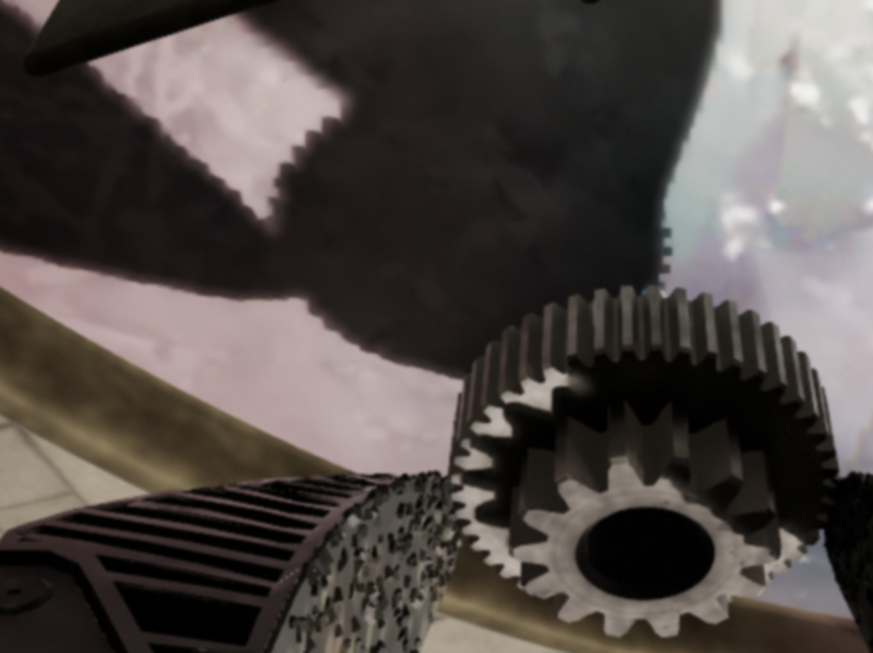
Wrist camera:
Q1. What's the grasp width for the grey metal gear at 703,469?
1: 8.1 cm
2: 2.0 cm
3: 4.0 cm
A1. 3

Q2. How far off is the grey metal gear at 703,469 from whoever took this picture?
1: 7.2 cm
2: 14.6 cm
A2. 2

